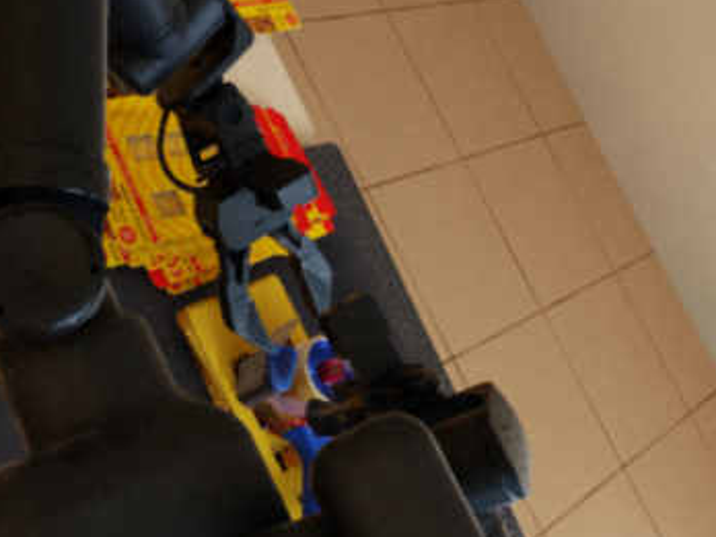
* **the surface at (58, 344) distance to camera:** 75.7 cm
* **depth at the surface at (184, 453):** 74.1 cm
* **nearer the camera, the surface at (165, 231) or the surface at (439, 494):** the surface at (439, 494)
